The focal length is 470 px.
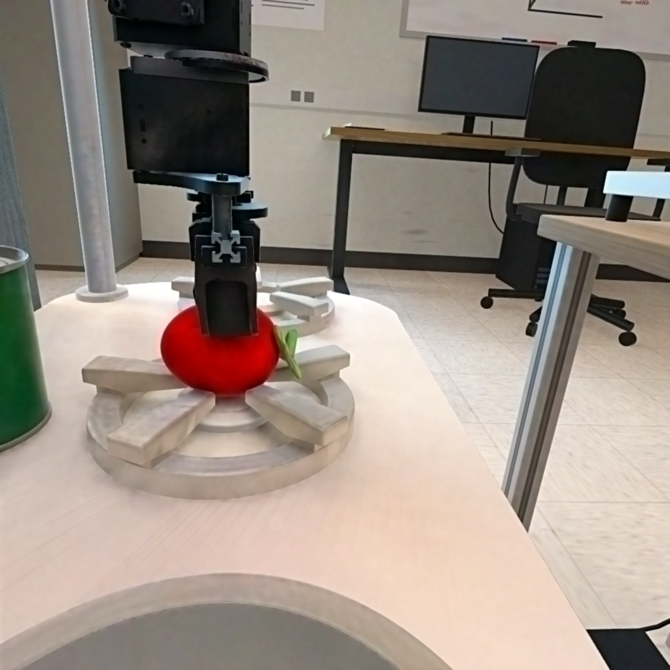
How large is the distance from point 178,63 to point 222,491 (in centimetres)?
16.4

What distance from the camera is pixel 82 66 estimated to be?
13.81 inches

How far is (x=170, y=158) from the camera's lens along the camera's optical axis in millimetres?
186

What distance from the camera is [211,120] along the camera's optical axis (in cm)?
18.5

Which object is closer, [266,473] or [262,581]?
[262,581]

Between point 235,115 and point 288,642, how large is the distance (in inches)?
7.37

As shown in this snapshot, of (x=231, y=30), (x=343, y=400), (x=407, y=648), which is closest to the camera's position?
(x=407, y=648)

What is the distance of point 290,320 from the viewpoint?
361 millimetres

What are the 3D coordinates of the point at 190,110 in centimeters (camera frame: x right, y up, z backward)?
(-5.6, 8.6, -18.2)

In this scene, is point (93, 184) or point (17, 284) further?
point (93, 184)

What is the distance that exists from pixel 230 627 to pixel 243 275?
0.388ft

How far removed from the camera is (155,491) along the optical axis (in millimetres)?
187

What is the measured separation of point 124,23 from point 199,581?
0.20 meters

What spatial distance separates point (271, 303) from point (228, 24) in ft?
0.77

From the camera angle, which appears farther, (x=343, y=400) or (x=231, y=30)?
(x=343, y=400)

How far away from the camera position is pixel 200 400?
0.21 m

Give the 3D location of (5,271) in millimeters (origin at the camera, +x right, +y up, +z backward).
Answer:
(-135, 26, -193)

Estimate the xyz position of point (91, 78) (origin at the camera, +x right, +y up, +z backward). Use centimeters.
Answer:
(-18.5, 19.5, -35.9)

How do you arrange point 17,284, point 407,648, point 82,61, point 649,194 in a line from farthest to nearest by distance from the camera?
point 649,194 → point 82,61 → point 17,284 → point 407,648

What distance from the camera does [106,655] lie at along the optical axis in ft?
0.45

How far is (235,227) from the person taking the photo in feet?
0.57

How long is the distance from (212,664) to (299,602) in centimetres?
3.4

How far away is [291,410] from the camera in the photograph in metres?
0.21
